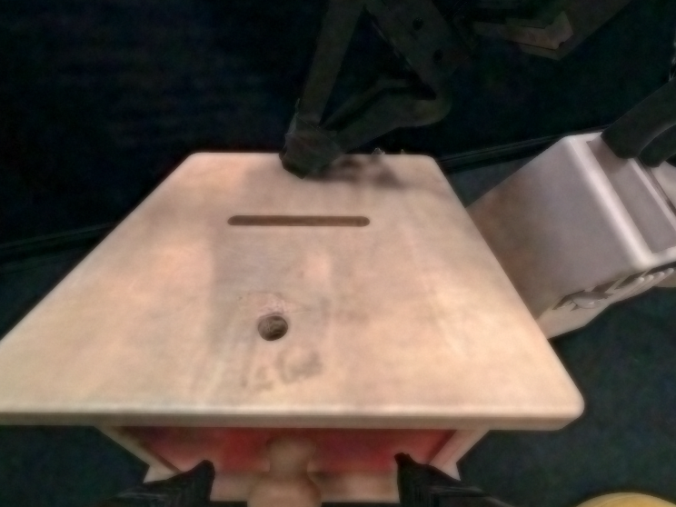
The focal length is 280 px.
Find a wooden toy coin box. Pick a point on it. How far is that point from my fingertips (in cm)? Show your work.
Where the fingertips would meet: at (306, 467), depth ≈ 9.5 cm
Wooden toy coin box: at (347, 279), depth ≈ 9.4 cm
Ahead = object depth - fingertip depth = 9.4 - 9.5 = -0.1 cm
Right of the fingertips ≈ 1.4 cm
Down from the fingertips ≈ -6.3 cm
Distance = √(ahead² + right² + down²) = √((-0.1)² + 1.4² + (-6.3)²) = 6.5 cm
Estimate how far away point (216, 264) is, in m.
0.099
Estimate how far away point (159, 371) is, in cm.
7.0
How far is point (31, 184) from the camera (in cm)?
23.7
